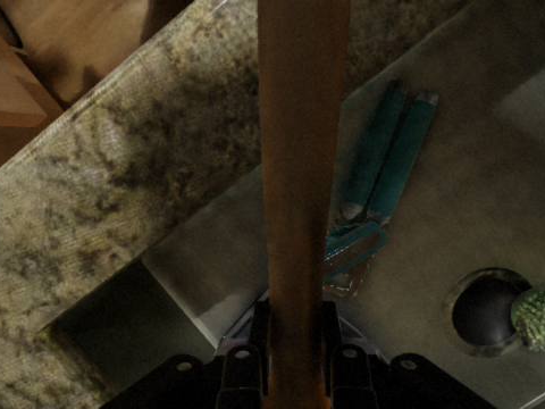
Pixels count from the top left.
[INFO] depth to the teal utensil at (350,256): 0.329m
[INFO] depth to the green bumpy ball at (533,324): 0.352m
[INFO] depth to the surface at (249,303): 0.400m
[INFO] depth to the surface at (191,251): 0.393m
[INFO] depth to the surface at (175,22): 0.210m
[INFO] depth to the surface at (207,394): 0.120m
